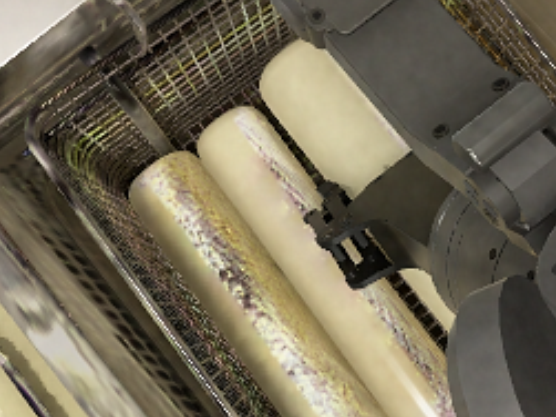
1. What depth does the camera see pixel <38, 41> at, in centimetres?
37.9
2. Pixel <284, 340> from the fryer basket near <116, 231>, distance, in centimetres?
9.3
3. When you look at this photo, can you tell me which of the two, pixel <512, 382> or pixel <468, 74>, is positioned farther away from the camera that took it?
pixel <468, 74>
